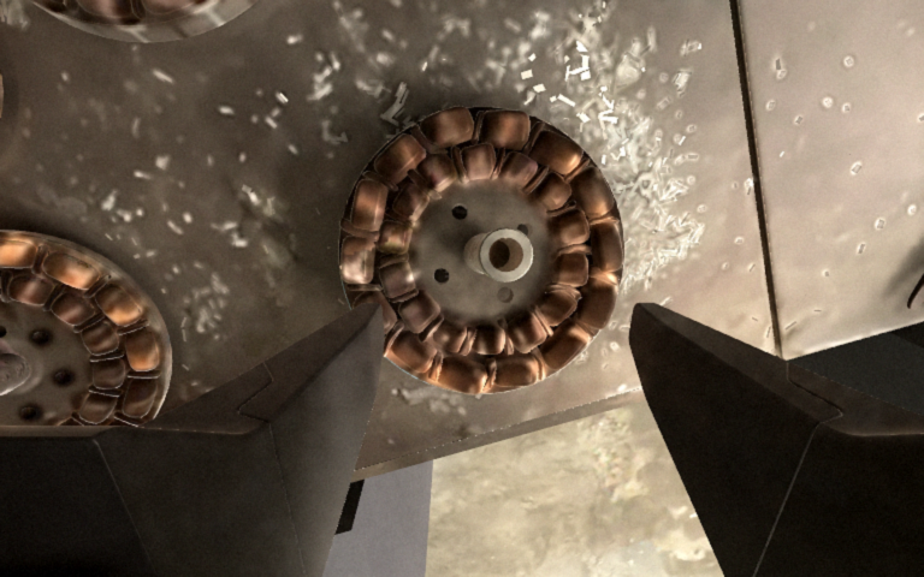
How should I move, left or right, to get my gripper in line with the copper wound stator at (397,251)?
I'm going with left.
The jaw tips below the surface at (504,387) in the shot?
No.
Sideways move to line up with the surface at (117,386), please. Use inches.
Looks like 7.8 in left.
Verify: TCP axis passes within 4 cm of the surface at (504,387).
no
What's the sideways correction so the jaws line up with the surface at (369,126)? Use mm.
About 60 mm left.
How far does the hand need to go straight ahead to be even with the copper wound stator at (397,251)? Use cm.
Approximately 11.1 cm.
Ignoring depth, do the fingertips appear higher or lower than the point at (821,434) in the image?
In the image, the fingertips appear higher than the point at (821,434).
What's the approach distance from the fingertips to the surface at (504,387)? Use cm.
Close to 9.4 cm.
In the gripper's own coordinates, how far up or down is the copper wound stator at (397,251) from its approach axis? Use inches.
It's 1.0 in down.
